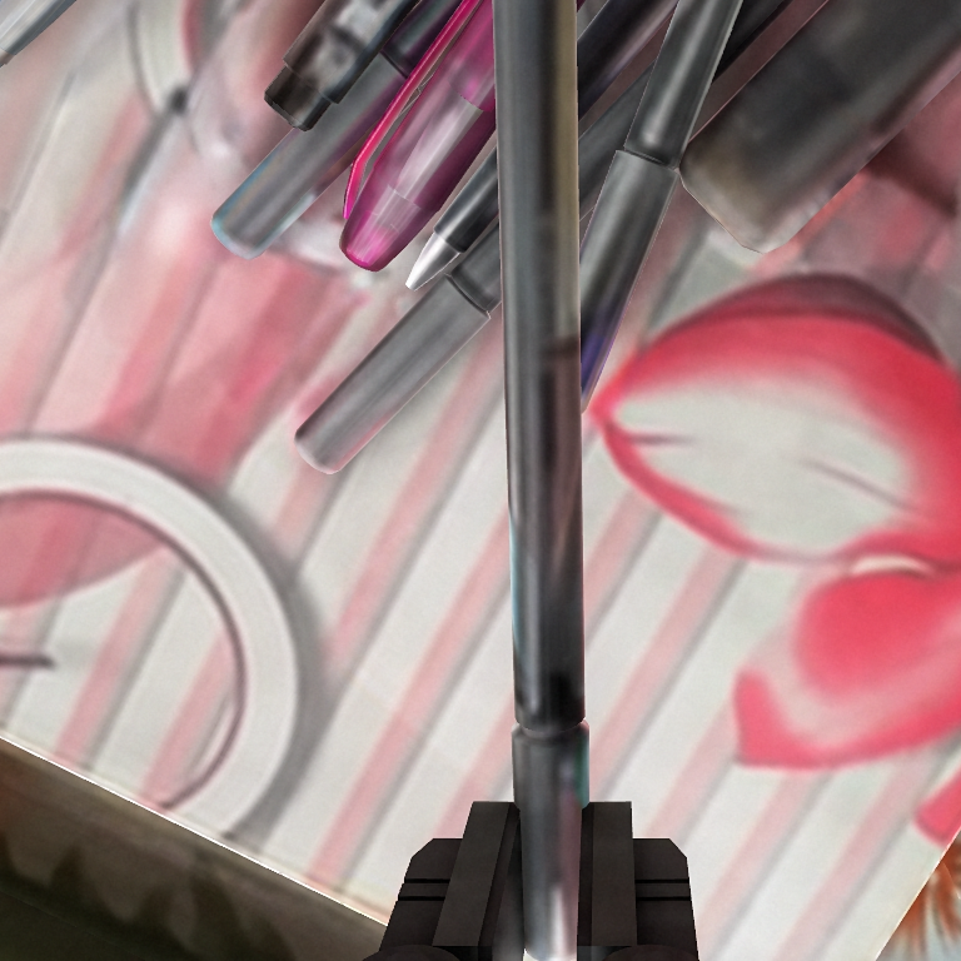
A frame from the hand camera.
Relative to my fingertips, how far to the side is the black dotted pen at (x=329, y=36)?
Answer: 3.4 centimeters left or so.
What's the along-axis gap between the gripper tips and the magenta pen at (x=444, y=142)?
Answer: Still 4.7 centimeters.
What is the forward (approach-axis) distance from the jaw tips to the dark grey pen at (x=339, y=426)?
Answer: Something like 5.1 centimeters.
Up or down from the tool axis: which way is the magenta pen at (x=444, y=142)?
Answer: Go up.
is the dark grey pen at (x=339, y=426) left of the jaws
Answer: Yes
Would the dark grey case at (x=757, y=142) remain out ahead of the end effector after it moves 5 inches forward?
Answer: No
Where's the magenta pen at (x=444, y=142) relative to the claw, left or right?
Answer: I'm going with left.
